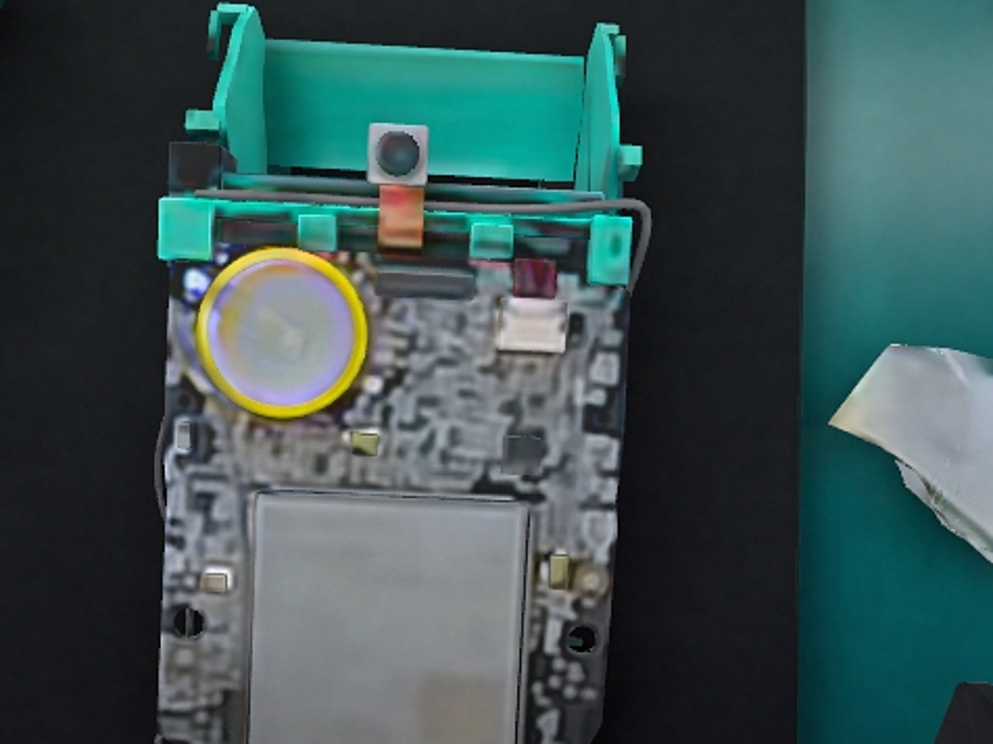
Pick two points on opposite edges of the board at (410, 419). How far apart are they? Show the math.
Real size ≈ 6.8 cm
Opposite edges: (164, 418), (623, 420)
Size in pixels = sqrt((623 - 164)^2 + (420 - 418)^2) = 459 px
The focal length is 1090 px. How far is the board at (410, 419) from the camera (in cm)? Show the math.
Depth = focal length * real size / size in pixels = 1090 * 6.8 / 459 = 16.1 cm
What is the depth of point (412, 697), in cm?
16.3
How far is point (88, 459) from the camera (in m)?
0.196
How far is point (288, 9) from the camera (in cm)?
21.9
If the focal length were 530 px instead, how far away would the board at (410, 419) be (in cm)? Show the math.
Depth = focal length * real size / size in pixels = 530 * 6.8 / 459 = 7.9 cm
